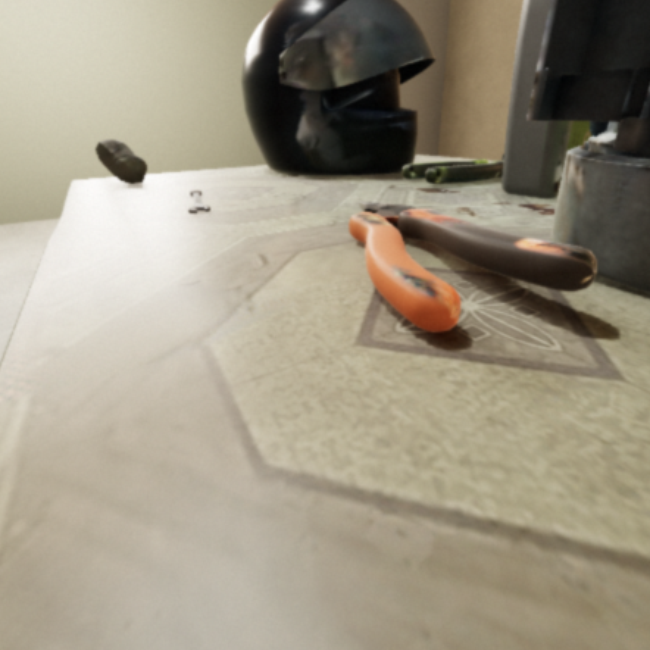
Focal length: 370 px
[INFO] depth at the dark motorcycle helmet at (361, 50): 42.2 centimetres
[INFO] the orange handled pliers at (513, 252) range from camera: 14.6 centimetres
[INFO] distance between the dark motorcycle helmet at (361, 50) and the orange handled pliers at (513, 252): 42.8 centimetres
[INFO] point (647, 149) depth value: 14.3 centimetres
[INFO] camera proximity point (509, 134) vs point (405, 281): Point (405, 281)
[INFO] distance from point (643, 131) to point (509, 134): 23.4 centimetres
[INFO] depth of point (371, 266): 16.7 centimetres
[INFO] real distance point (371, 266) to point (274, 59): 45.2 centimetres
